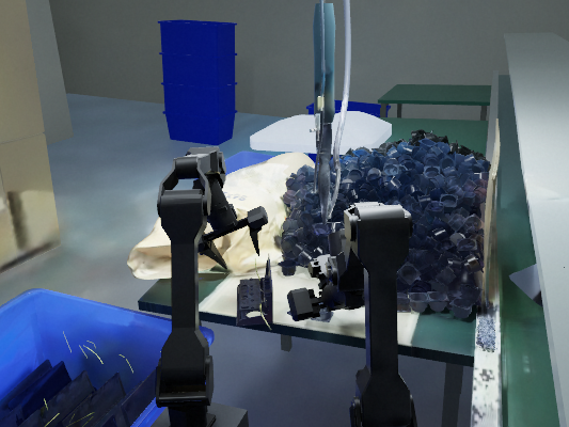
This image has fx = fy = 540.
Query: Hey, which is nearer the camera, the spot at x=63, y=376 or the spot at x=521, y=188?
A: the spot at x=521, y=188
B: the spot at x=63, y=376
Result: B
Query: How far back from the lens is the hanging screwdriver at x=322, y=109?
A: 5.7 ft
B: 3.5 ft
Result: B
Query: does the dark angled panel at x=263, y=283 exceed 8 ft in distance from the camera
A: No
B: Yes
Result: A
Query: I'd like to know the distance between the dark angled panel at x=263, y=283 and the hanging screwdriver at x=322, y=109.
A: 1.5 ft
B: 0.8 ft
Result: A
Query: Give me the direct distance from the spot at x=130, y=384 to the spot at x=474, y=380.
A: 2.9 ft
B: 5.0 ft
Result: A
